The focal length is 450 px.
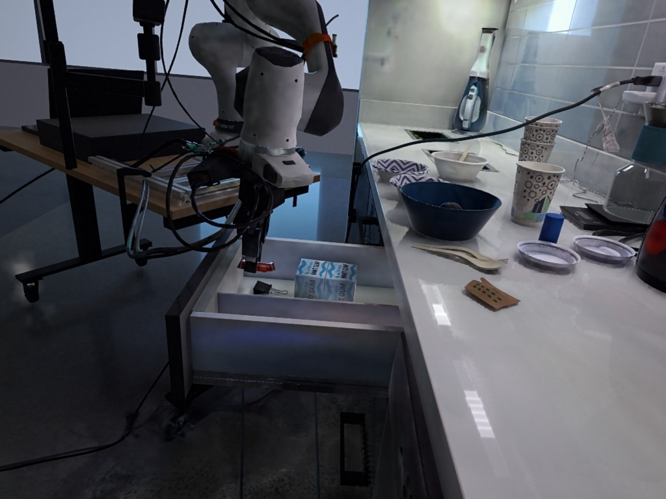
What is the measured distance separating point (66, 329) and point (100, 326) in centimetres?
12.8

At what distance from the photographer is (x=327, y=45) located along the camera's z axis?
77.7 cm

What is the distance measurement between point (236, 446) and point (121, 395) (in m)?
0.473

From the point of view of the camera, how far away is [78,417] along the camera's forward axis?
4.752ft

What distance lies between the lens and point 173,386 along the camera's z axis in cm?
63.0

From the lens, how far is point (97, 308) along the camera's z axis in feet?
6.679

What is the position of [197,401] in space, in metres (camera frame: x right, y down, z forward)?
(-0.472, 0.529, 1.556)

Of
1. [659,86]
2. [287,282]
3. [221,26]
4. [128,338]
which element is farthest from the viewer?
[128,338]

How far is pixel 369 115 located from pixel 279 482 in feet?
5.123

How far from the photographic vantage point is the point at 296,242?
0.876 meters

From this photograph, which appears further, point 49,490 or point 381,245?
point 49,490

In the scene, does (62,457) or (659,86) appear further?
(62,457)

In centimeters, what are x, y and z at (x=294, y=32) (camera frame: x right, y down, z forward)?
(-7.1, -39.6, 81.5)

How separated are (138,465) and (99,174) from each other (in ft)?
2.847

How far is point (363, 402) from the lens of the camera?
987 mm

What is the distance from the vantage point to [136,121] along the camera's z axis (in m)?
1.704

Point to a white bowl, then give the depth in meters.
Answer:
(473, 164), 1.126 meters

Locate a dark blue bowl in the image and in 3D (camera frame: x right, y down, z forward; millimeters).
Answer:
(419,203), at (142, -75, 734)

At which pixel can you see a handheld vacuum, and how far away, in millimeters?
(471,117), 1965 millimeters

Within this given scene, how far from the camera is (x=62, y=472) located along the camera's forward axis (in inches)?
49.66

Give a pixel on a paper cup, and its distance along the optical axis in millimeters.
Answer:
[532,200], 843 millimeters
